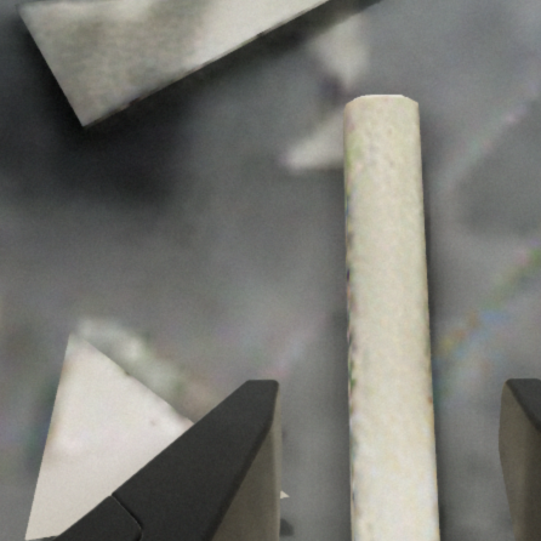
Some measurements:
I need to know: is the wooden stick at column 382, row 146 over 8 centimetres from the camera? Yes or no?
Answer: yes
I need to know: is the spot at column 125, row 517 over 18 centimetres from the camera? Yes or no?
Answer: no
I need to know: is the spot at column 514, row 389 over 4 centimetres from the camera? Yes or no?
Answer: yes
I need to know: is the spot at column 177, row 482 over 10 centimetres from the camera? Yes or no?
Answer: no
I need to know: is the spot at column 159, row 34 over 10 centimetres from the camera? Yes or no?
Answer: yes
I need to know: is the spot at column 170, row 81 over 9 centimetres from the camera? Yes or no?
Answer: yes
